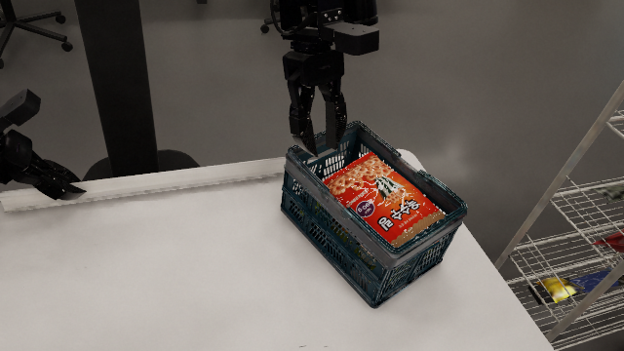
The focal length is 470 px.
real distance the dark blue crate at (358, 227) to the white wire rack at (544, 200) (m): 0.74
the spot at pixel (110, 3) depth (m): 1.15
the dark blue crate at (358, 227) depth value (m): 0.79
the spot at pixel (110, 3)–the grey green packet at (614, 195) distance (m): 1.43
